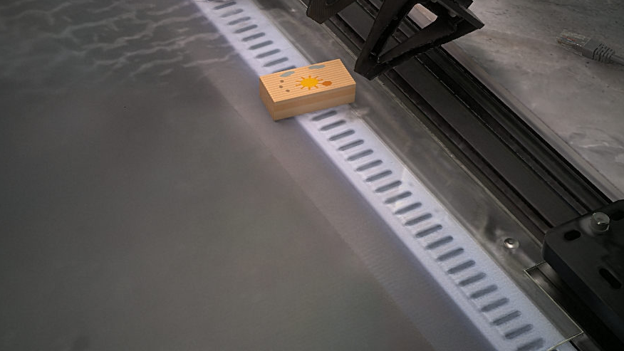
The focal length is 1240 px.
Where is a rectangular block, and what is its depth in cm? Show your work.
Pixel: (330, 91)
Endpoints: (262, 99), (353, 78)
Span in pixels = sqrt((353 - 262)**2 + (99 - 78)**2) = 93 px
Real span ~ 6.2 cm
Distance = focal length * real span / span in pixels = 1240 * 6.2 / 93 = 82.7 cm
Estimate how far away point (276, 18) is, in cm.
90.1
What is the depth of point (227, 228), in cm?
73.7
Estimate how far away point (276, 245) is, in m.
0.728
